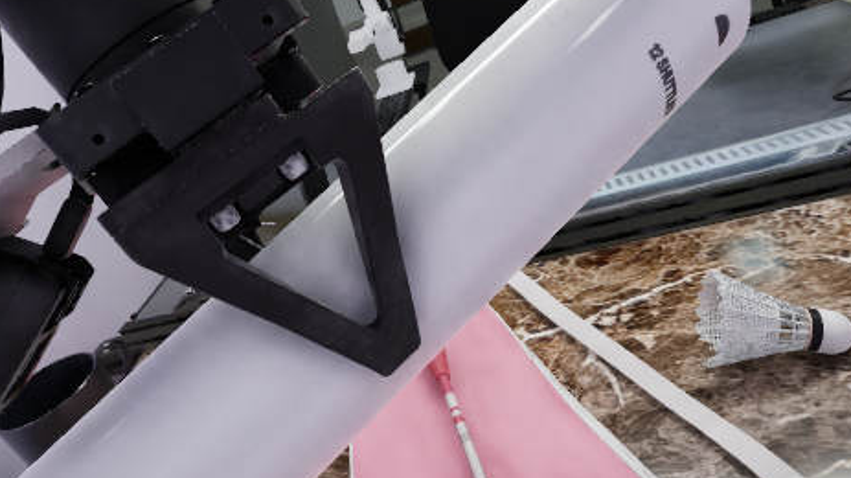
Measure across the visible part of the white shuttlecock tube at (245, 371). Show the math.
Real size: about 6.0 cm
Edge pixels: (193, 315), (330, 463)
Size in pixels = sqrt((330 - 193)^2 + (463 - 315)^2) = 202 px
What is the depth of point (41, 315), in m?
0.15
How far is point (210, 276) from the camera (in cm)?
12.5
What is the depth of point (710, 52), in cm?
18.0
